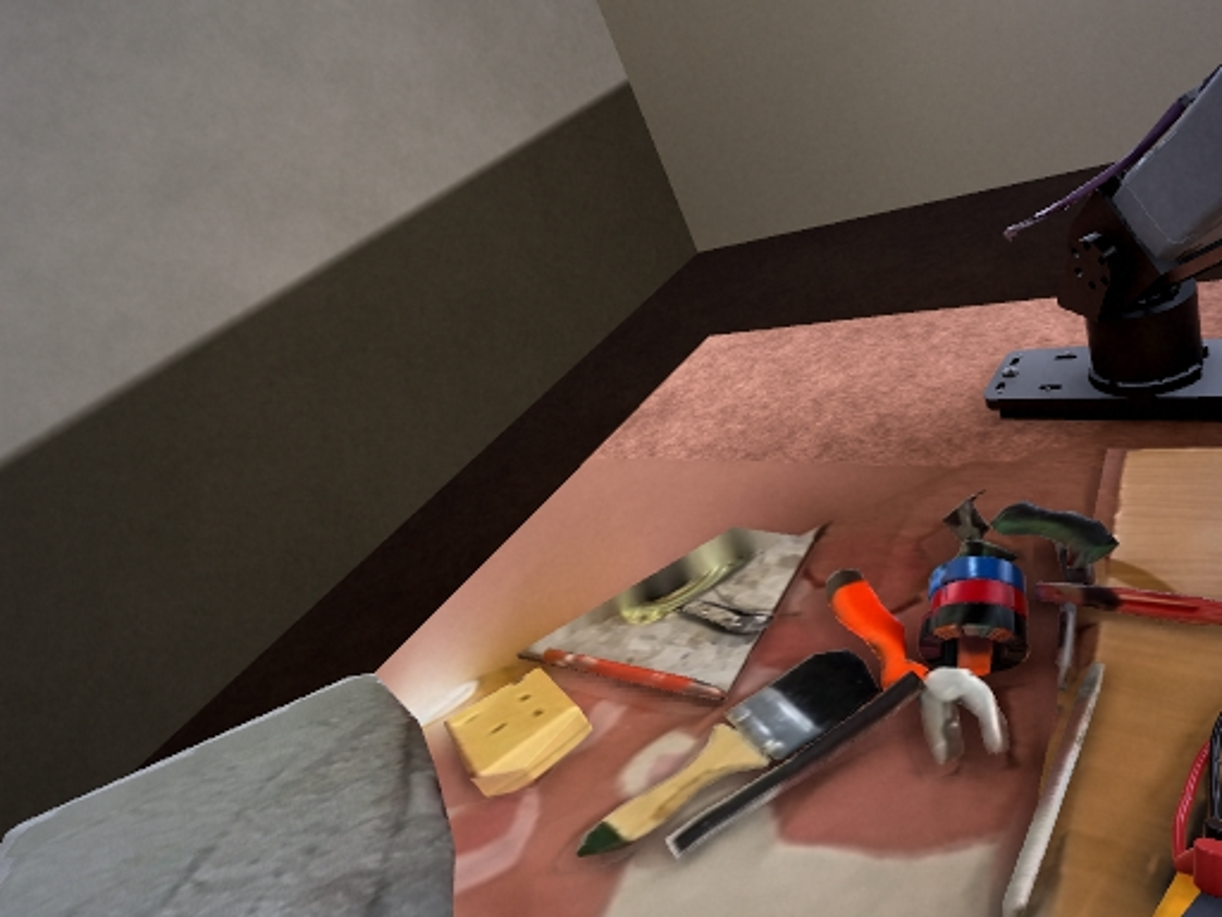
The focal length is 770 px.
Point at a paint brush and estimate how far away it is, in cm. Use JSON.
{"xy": [772, 710], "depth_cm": 43.3}
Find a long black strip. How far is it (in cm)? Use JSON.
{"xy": [721, 813], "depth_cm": 39.9}
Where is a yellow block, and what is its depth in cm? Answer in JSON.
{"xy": [516, 731], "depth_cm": 50.1}
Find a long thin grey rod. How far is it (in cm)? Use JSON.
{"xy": [1017, 889], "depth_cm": 31.7}
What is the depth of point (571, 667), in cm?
54.5
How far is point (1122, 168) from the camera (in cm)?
42.9
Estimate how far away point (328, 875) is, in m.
0.42
